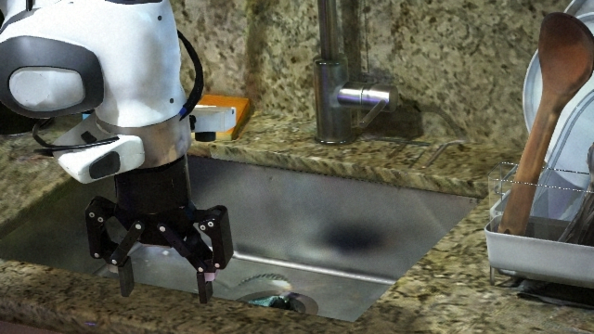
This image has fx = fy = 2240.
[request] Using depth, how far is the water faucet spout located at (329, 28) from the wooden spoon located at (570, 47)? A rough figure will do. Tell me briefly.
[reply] Around 63 cm.
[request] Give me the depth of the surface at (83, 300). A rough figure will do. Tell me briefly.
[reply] Maybe 251 cm.
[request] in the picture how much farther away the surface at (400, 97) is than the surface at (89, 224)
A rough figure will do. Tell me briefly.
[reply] Depth difference is 69 cm.
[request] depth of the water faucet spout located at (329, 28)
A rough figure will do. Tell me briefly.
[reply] The depth is 284 cm.
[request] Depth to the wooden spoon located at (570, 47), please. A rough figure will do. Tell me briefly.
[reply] I'd say 226 cm.
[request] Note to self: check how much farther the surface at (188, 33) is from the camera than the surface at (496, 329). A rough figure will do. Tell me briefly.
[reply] Around 64 cm deeper.
